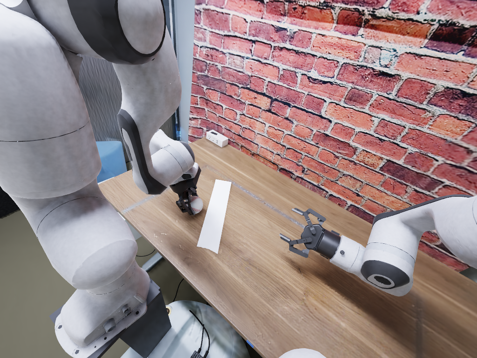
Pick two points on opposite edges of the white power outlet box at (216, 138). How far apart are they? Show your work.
Actual span ≈ 15.3 cm
Edges: (206, 132), (227, 144)
Span in pixels = √((227 − 206)² + (144 − 132)²) = 24 px
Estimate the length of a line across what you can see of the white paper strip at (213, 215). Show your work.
Actual span ≈ 8.0 cm
Edges: (205, 214), (224, 218)
Span in pixels = √((224 − 205)² + (218 − 214)²) = 19 px
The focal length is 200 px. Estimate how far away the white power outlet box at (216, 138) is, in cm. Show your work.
Depth = focal length × actual span ÷ span in pixels = 200 × 15.3 ÷ 24 = 127.5 cm
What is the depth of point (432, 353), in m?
0.579
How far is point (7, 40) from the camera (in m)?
0.165
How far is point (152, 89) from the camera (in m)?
0.346
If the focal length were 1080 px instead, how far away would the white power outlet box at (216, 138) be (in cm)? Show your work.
Depth = focal length × actual span ÷ span in pixels = 1080 × 15.3 ÷ 24 = 688.5 cm
